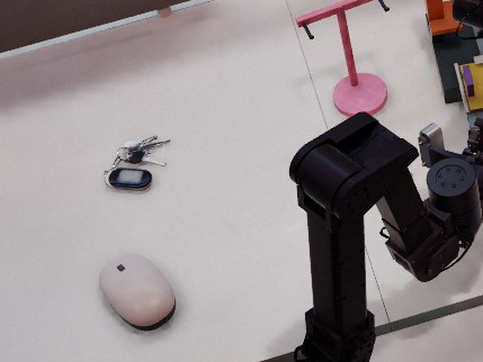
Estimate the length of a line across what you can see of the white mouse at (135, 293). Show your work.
True size ≈ 8.1 cm
Opposite edges: (114, 310), (163, 273)
Size in the image = √((163 - 114)² + (310 - 273)²) = 61 px
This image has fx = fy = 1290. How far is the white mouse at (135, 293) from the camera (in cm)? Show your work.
Distance = focal length · true size / size in the image = 1290 · 8.1 / 61 = 171.3 cm
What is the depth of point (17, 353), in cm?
174.8
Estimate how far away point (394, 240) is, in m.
1.570
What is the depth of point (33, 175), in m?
1.956
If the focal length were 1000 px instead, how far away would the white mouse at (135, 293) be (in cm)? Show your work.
Distance = focal length · true size / size in the image = 1000 · 8.1 / 61 = 132.8 cm
